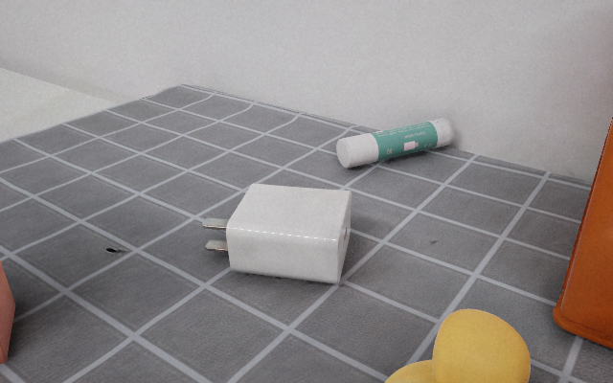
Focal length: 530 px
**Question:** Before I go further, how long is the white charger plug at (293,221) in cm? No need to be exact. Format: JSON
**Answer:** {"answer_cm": 7}

